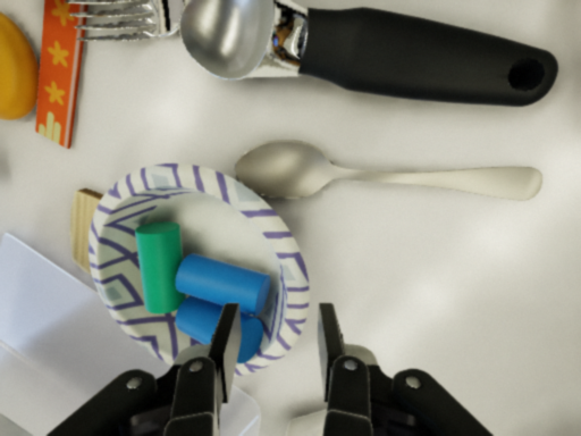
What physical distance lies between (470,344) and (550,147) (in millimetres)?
131

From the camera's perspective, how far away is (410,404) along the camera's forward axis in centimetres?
8.7

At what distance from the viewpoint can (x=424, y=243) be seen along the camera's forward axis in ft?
0.607

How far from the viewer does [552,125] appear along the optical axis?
15.2cm

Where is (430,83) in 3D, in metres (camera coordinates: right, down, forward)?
(0.065, -0.062, 0.137)

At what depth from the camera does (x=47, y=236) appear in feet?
0.836

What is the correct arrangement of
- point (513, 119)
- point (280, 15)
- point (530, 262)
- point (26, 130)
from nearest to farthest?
point (280, 15)
point (513, 119)
point (530, 262)
point (26, 130)

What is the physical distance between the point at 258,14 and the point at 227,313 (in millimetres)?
148

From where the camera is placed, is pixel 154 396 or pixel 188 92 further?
pixel 188 92

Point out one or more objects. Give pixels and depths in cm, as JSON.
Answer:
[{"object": "black handled utensil", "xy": [348, 50], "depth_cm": 13.8}, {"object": "silver spoon", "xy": [255, 168], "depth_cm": 18.2}, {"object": "green cylinder", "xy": [158, 244], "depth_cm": 19.2}, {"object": "blue block", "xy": [199, 273], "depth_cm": 19.7}, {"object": "silver fork", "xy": [170, 25], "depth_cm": 17.3}]

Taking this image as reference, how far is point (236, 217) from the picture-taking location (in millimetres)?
206

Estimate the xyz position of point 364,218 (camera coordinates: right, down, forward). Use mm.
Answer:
(47, 0, 188)

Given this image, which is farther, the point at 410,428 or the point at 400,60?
the point at 400,60

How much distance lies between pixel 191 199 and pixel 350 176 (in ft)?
0.357

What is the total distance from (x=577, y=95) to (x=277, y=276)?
0.626ft

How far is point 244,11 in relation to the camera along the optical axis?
15.7 centimetres

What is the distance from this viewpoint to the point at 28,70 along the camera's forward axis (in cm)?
19.8

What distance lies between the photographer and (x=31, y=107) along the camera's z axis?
212mm
